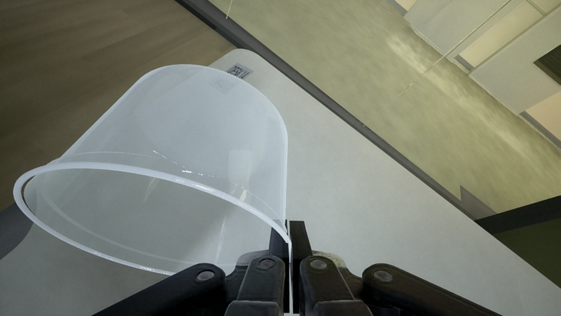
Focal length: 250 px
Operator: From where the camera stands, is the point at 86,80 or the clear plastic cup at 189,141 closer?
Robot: In the depth comparison of the point at 86,80 and the clear plastic cup at 189,141, the closer one is the clear plastic cup at 189,141.
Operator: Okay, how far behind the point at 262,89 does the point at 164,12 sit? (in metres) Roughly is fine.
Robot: Along the optical axis, the point at 164,12 is offset behind the point at 262,89 by 1.07 metres.
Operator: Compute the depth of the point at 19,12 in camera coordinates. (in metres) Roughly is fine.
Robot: The distance between the lens and the point at 19,12 is 1.04 metres.
